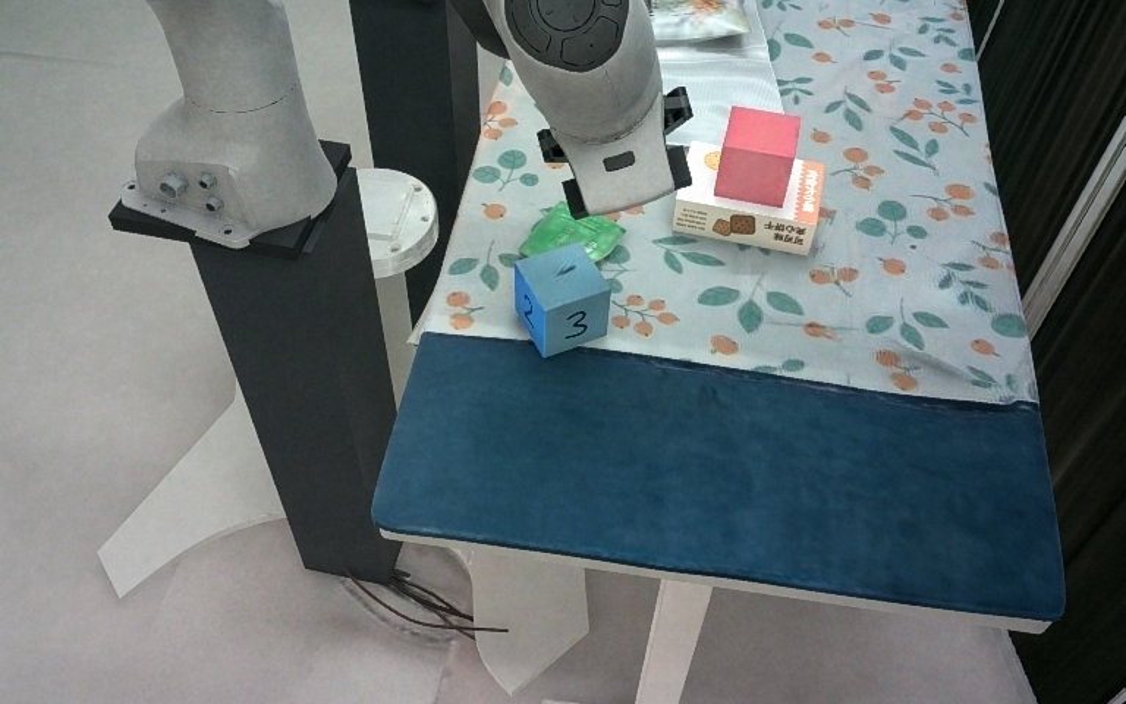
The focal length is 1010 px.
Q1. Tell me how wide the pink red cube block at pixel (758, 162) is.
(A) 38 mm (B) 71 mm
A1. (B)

Q2. Depth estimate for the pink red cube block at pixel (758, 162), please.
(A) 4376 mm (B) 1005 mm (C) 481 mm (D) 2097 mm
A2. (B)

Q3. Depth to the blue cube block at pixel (560, 283), please.
(A) 437 mm (B) 934 mm
A3. (B)

